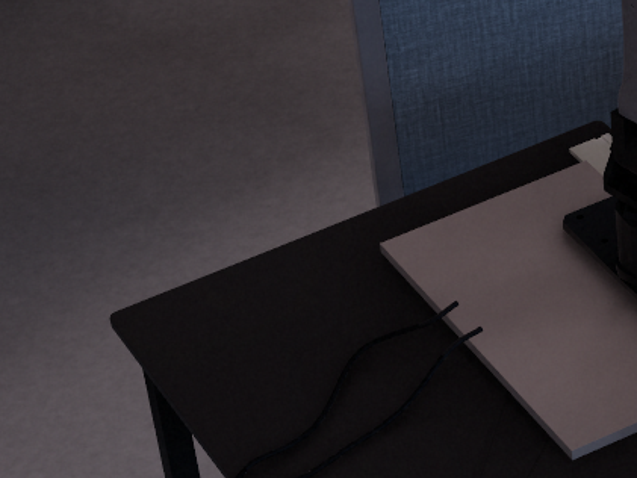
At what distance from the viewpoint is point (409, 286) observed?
7.916 feet

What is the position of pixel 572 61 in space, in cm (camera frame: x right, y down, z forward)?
(23.8, -16.6, 270.6)

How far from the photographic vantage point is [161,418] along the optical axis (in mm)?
2448

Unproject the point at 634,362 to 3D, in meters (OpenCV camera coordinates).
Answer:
(0.250, 0.097, 2.284)

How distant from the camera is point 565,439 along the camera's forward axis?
2221 millimetres

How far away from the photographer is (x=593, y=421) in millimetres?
2234

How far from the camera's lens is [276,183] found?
3782 mm

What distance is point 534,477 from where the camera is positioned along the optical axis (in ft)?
7.237

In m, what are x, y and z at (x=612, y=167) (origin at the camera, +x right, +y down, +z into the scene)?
(0.236, -0.058, 2.331)

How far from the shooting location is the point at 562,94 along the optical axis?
2725 millimetres

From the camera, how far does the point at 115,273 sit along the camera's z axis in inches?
144.48

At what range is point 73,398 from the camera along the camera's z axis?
348.0cm
